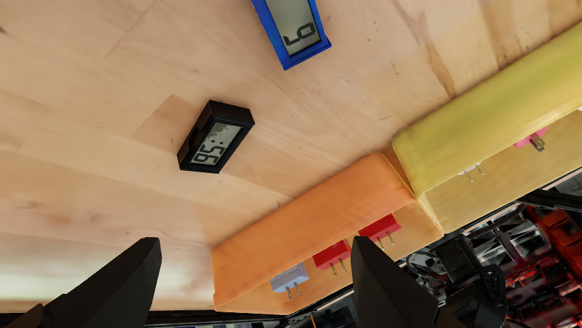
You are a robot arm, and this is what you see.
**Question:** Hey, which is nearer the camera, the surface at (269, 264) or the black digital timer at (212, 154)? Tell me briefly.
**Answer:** Closer: the black digital timer at (212, 154)

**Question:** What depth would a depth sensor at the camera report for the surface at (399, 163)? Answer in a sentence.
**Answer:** I'd estimate 435mm.

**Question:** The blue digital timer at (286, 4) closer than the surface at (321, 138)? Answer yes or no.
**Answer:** yes

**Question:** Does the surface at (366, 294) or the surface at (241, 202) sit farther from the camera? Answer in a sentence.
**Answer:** The farther one is the surface at (241, 202).

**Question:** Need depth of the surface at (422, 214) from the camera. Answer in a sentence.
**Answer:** It's about 506mm away.

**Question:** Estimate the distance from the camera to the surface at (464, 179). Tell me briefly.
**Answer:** Estimated at 494mm.

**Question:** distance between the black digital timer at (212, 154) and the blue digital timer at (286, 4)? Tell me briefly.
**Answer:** Estimated: 127mm.

